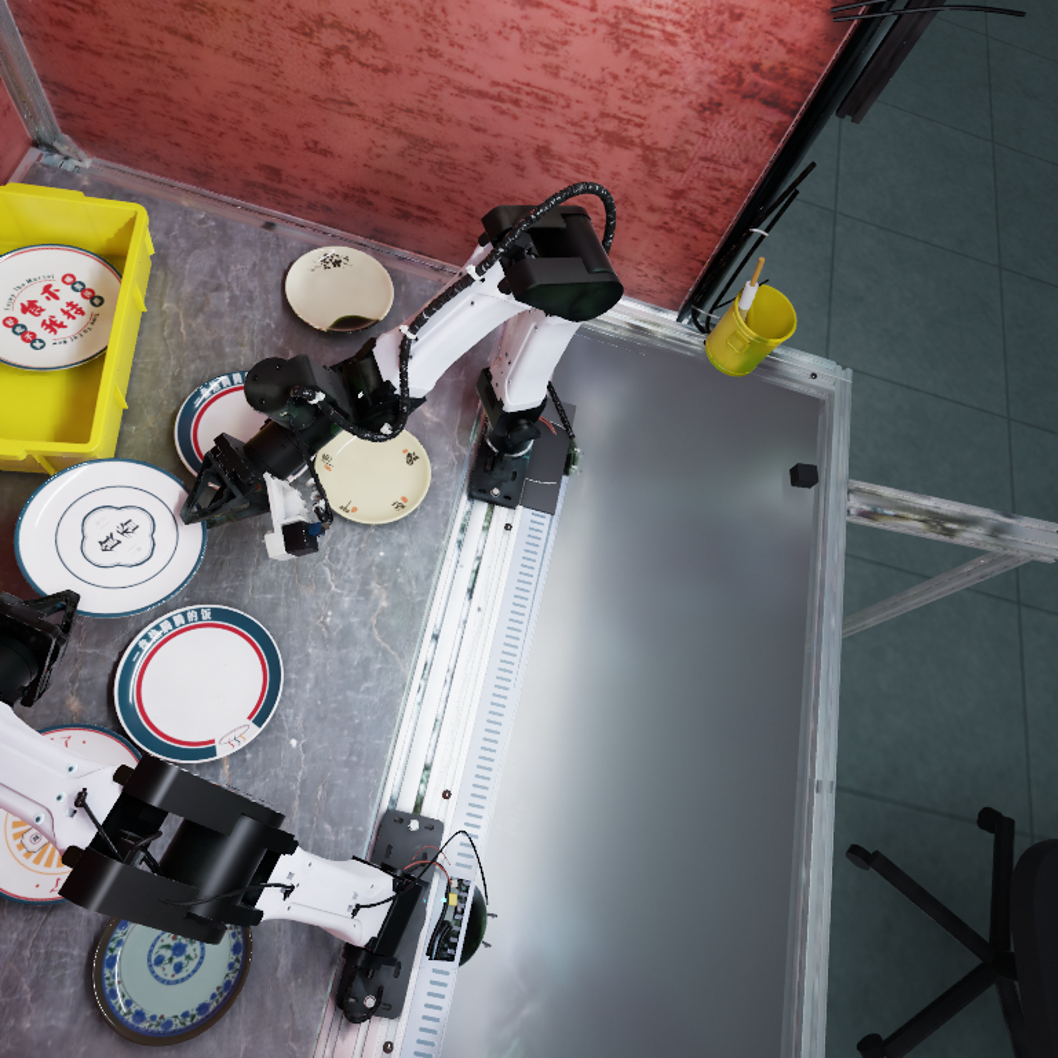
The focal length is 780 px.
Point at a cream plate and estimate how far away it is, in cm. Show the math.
Location: (345, 274)
Opposite edges: (285, 289), (393, 289)
Span in pixels = 393 - 285 = 108 px
True span ≈ 15.2 cm
Distance = focal length × true span / span in pixels = 780 × 15.2 / 108 = 109.8 cm
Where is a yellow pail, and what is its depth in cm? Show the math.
Location: (730, 347)
Opposite edges: (728, 310), (770, 352)
Span in pixels = √((770 - 728)² + (352 - 310)²) = 59 px
True span ≈ 9.0 cm
Distance = focal length × true span / span in pixels = 780 × 9.0 / 59 = 119.0 cm
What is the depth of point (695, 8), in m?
0.83
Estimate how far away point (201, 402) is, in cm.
102.7
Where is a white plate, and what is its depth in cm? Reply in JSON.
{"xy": [98, 511], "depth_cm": 84.1}
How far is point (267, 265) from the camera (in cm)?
113.8
